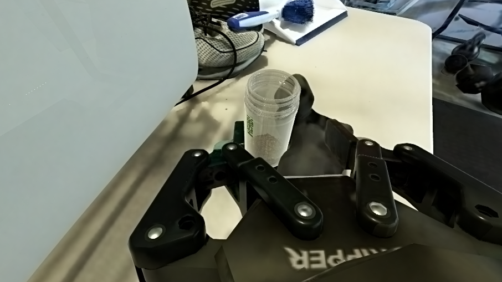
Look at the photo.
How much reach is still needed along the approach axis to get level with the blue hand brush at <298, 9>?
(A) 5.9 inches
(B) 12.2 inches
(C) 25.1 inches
(B) 12.2 inches
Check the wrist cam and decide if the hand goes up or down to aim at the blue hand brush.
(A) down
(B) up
(B) up
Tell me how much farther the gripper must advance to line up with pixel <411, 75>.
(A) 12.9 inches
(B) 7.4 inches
(B) 7.4 inches
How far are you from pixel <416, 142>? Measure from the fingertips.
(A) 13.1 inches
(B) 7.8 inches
(B) 7.8 inches
